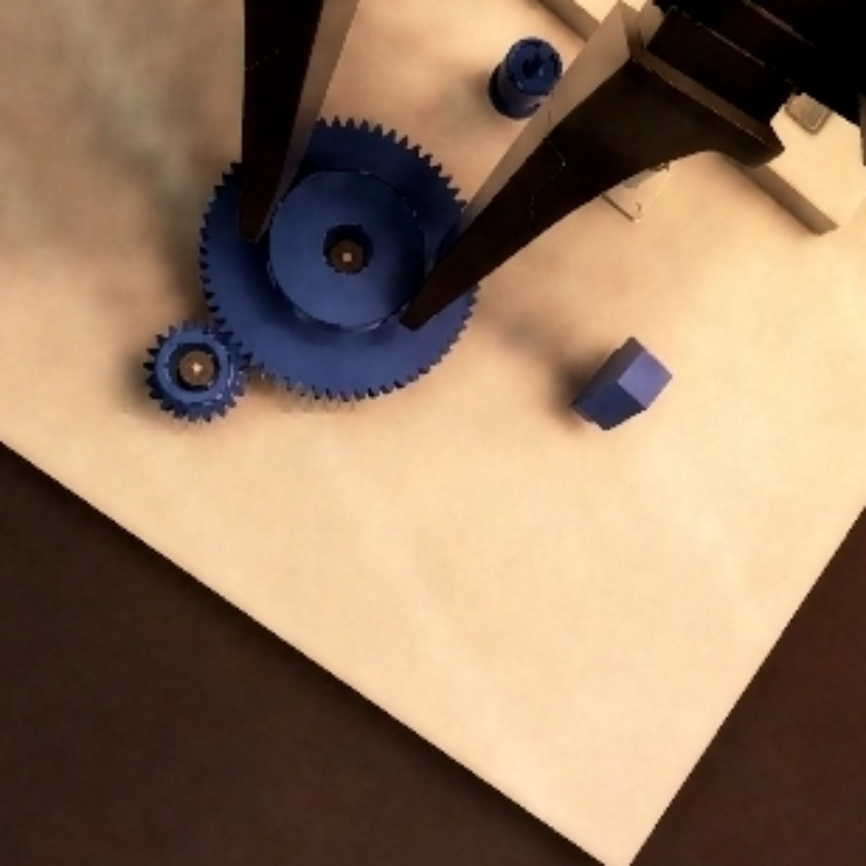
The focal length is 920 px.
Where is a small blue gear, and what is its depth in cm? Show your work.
Pixel: (229, 369)
Edge pixels: (154, 389), (238, 355)
Size in pixels = √((238 − 154)² + (389 − 355)²) = 91 px
Real size ≈ 1.9 cm
Distance = focal length × real size ÷ size in pixels = 920 × 1.9 ÷ 91 = 19.2 cm
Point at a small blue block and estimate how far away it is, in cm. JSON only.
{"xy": [608, 406], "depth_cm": 20.6}
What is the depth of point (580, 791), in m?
0.223
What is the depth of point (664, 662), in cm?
22.7
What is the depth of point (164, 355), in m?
0.188
